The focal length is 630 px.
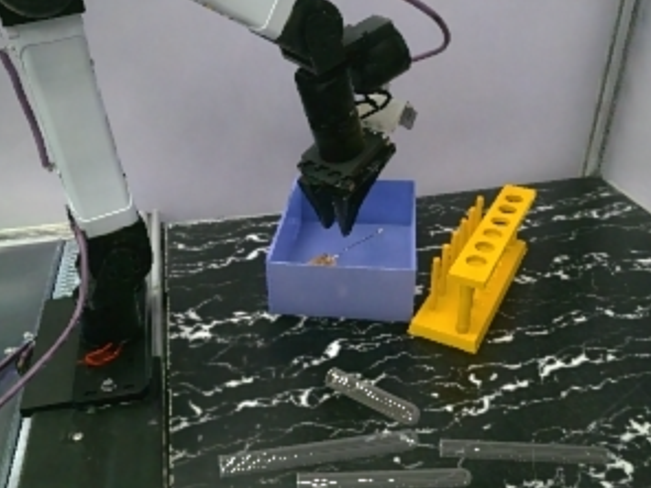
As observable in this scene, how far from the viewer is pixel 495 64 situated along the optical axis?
3.160ft

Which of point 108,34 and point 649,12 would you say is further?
point 649,12

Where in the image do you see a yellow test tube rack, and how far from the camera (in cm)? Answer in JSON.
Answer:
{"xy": [489, 267], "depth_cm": 65.1}

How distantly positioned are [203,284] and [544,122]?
622mm

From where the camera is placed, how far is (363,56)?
65.6cm

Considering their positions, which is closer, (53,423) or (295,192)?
(53,423)

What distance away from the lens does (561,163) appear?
1.084 meters

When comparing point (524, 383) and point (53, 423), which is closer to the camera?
point (53, 423)

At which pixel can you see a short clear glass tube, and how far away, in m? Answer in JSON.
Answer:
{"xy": [405, 407], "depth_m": 0.581}

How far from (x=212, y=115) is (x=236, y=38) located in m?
0.114

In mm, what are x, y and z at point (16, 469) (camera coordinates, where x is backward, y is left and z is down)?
(-548, 272, 199)

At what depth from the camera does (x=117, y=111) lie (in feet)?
2.873

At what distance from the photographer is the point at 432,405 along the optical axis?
609 millimetres

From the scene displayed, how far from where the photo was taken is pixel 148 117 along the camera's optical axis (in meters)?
0.890

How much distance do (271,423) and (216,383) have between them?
0.265 feet

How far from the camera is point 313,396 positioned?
0.622 m

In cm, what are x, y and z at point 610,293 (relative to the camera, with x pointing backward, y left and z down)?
(-76.1, -34.6, 6.0)

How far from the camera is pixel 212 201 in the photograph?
3.206 feet
